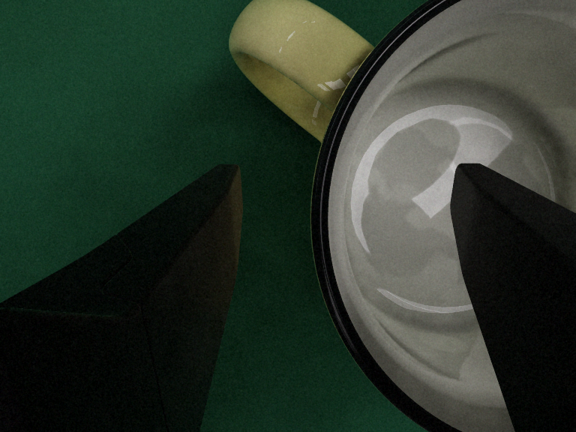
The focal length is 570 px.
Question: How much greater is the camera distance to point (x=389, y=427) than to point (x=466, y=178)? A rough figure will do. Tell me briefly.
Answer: Subtracting the depth of point (x=466, y=178) from that of point (x=389, y=427) gives 4 in.

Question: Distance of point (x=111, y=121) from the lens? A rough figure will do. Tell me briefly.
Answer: From the viewpoint of this photo, point (x=111, y=121) is 7 in away.

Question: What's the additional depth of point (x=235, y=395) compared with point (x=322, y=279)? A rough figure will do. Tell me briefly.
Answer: Point (x=235, y=395) sits deeper in the scene than point (x=322, y=279), by 3 in.

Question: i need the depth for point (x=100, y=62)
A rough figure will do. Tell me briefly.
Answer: Point (x=100, y=62) lies at roughly 7 in from the camera.

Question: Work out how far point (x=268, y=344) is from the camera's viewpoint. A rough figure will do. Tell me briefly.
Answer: From where the picture was taken, point (x=268, y=344) is about 7 in away.

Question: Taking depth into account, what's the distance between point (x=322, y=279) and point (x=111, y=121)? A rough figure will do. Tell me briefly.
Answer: Between point (x=322, y=279) and point (x=111, y=121), the distance is 4 in.

